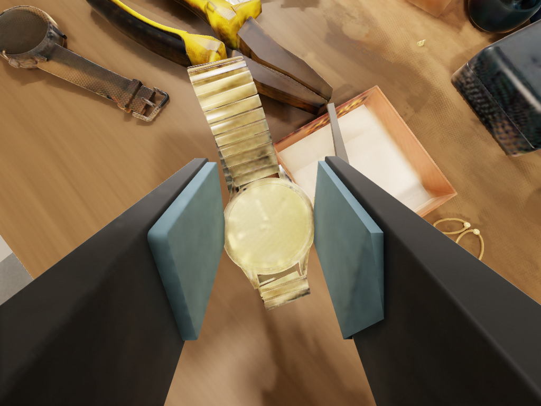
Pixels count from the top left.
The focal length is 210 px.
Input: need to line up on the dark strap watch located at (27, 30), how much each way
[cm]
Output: 17.2 left, 7.2 up
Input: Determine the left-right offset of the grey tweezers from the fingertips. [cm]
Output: 4.3 right
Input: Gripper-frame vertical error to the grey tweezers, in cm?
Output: 1.5 up
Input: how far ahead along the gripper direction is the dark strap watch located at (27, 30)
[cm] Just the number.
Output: 13.0
